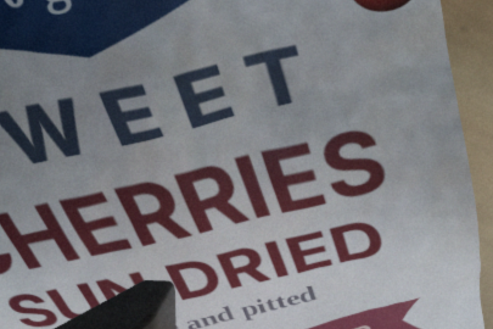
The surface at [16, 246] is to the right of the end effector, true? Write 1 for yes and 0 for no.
0
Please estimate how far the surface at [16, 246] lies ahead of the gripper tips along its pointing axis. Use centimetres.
5.9 centimetres ahead.
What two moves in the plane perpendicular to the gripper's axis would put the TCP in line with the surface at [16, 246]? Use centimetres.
Aligning the claw with the surface at [16, 246] in the tool frame takes 6.6 centimetres to the left and 1.5 centimetres down.
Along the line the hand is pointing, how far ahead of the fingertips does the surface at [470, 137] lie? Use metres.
0.168 metres.
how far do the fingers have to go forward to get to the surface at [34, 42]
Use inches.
Still 1.8 inches.
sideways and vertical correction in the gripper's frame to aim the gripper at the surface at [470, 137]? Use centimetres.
Go 4.9 centimetres to the right and 2.2 centimetres down.
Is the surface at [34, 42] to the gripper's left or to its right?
It's left for the surface at [34, 42].
